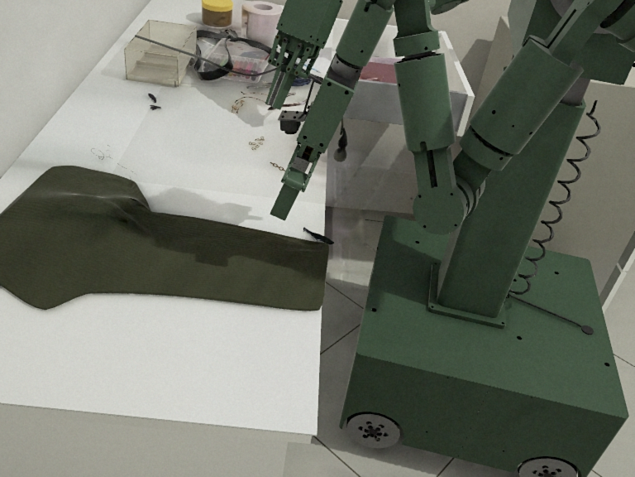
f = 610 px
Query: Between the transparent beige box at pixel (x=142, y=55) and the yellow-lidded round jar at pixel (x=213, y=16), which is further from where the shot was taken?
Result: The yellow-lidded round jar.
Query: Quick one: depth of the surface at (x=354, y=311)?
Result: Around 187 cm.
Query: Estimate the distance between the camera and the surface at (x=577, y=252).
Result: Around 180 cm.
